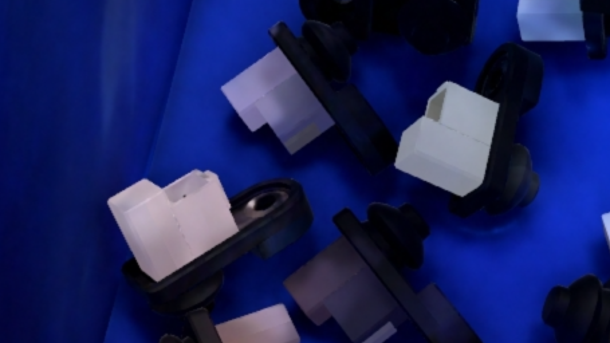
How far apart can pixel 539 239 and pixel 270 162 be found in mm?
70

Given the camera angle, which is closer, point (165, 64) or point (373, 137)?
point (373, 137)

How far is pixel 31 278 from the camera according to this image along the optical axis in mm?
225

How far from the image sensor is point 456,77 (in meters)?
0.304

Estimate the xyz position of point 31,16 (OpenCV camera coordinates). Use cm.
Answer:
(-4.8, -2.7, 20.8)

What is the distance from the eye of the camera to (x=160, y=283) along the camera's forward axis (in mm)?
257

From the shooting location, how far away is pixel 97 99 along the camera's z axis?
250 mm

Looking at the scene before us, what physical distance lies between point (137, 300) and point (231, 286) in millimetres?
23

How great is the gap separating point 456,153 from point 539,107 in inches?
1.60

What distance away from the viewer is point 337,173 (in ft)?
0.960

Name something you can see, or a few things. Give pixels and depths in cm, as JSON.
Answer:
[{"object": "black bracket", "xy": [291, 73], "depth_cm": 29.0}]

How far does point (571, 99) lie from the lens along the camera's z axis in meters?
0.299

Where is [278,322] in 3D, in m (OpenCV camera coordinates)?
(-0.006, 0.034, 0.261)

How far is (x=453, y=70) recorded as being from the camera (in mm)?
305

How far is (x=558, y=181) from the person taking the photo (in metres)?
0.288

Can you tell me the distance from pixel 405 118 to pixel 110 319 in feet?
0.295

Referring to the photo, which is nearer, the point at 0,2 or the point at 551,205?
the point at 0,2

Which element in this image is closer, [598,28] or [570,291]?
[570,291]
